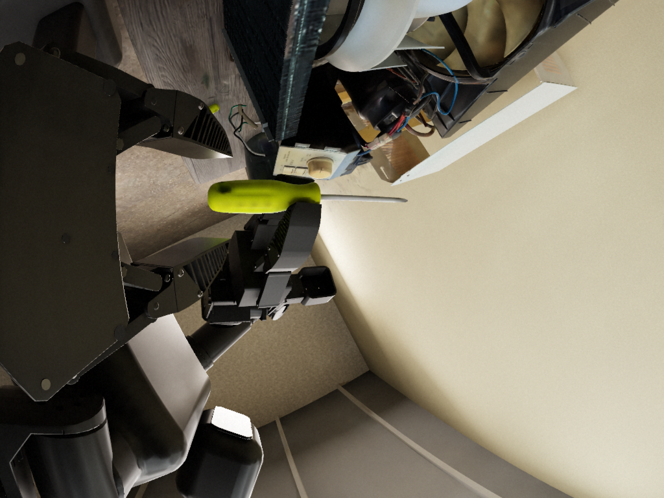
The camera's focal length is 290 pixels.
Centering the tool tip on the point at (x=328, y=115) calls for a sideways translation of 4.8 centimeters right.
To be level with the yellow-green screwdriver near (x=229, y=198), the gripper must still advance 2.4 centimeters.
Counting only the direction the gripper points, the point at (x=269, y=56) is ahead of the jaw tips by 5.1 centimeters.
The along-axis distance from the fingertips to the point at (x=127, y=358) works out to 1.1 centimeters.
From the hand camera's perspective, the point at (x=269, y=56) is offset from the gripper centerline by 12.0 centimeters up.
To be in line with the point at (x=269, y=56), the fingertips should slide 1.7 centimeters right.
